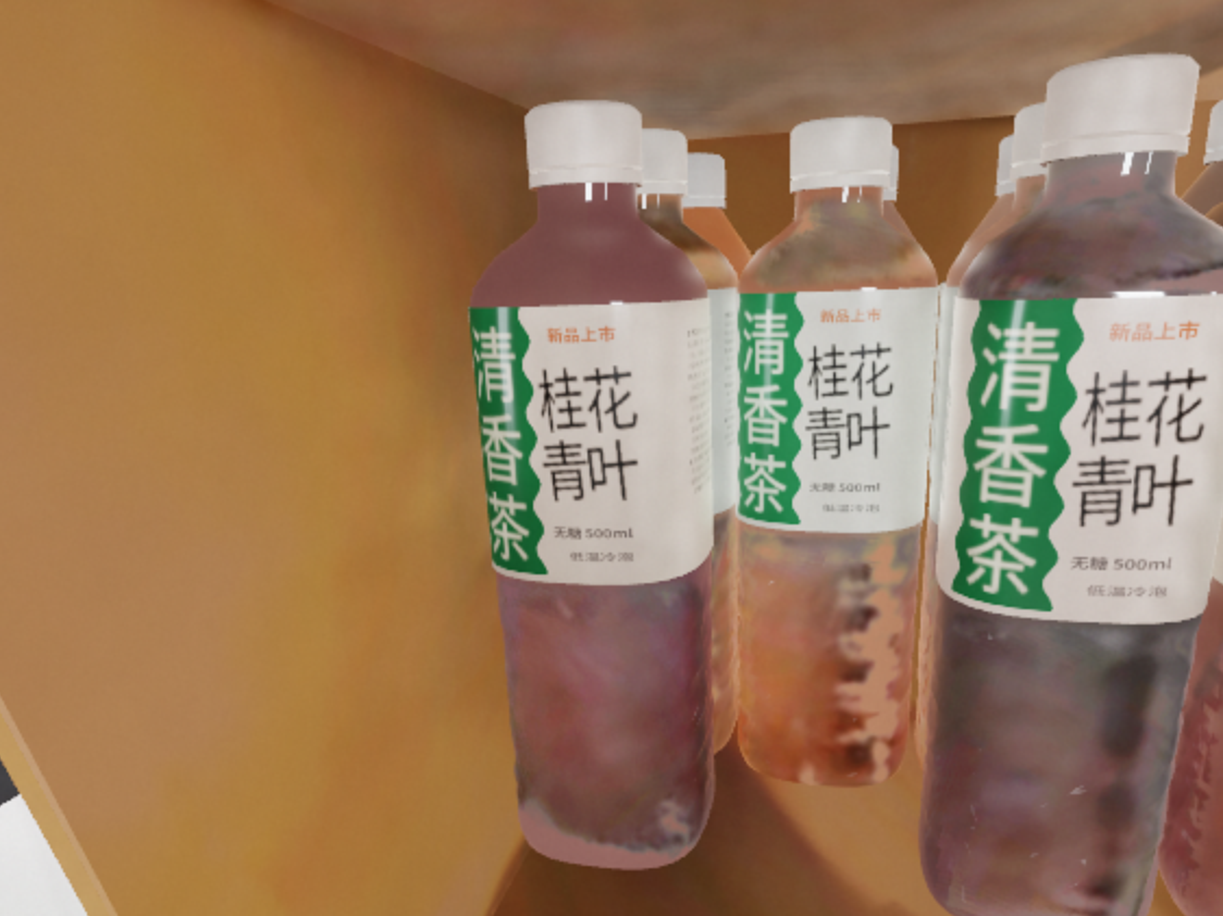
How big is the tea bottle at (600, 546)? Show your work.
Real size ≈ 18.1 cm
Endpoints: (582, 182), (616, 868)
Apparent size = √((616 - 582)² + (868 - 182)²) = 687 px
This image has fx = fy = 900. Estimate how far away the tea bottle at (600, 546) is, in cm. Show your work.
Distance from the camera = focal length · real size / apparent size = 900 · 18.1 / 687 = 23.7 cm
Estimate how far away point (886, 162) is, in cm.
25.5
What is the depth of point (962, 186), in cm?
33.2
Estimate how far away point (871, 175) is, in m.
0.252
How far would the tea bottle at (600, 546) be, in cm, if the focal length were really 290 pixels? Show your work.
Distance from the camera = focal length · real size / apparent size = 290 · 18.1 / 687 = 7.6 cm
